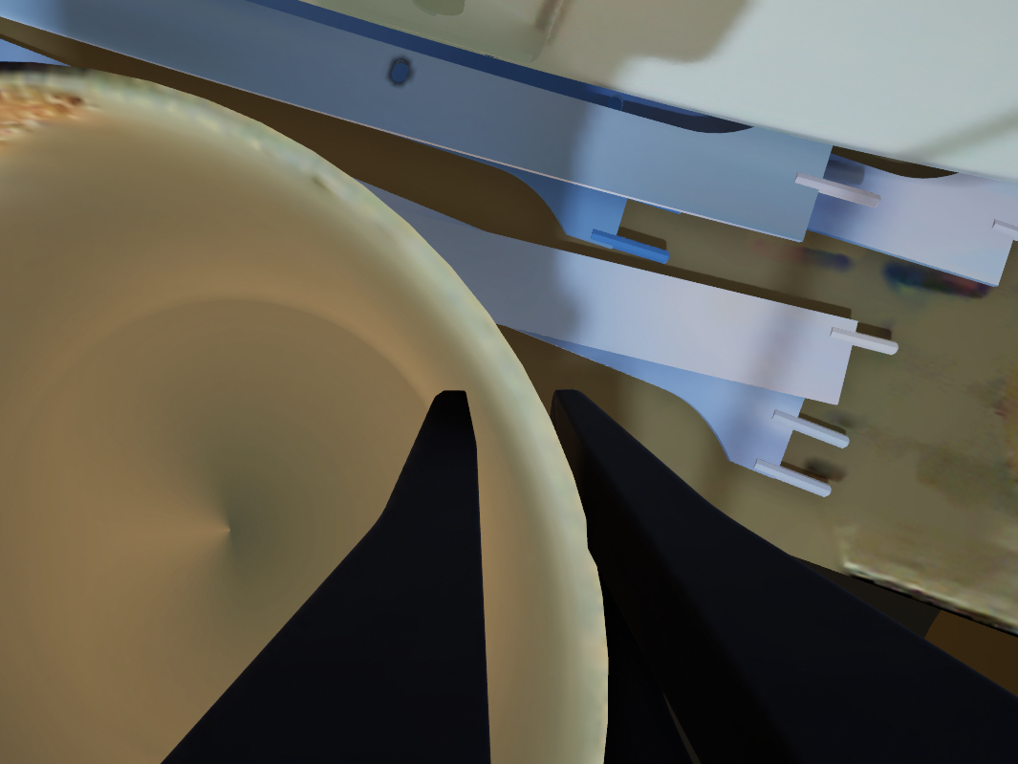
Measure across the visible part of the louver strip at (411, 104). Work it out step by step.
Real span ≈ 2.8 cm
Endpoints: (404, 137), (424, 54)
Apparent span = √((424 - 404)² + (137 - 54)²) = 85 px
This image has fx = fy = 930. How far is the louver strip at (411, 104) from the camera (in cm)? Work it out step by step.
Depth = focal length · real span / apparent span = 930 · 2.8 / 85 = 30.6 cm
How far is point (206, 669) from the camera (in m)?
0.212
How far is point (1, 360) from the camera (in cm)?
18.3
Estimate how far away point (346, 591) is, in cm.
6.1
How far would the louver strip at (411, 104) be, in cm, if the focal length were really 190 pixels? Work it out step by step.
Depth = focal length · real span / apparent span = 190 · 2.8 / 85 = 6.3 cm
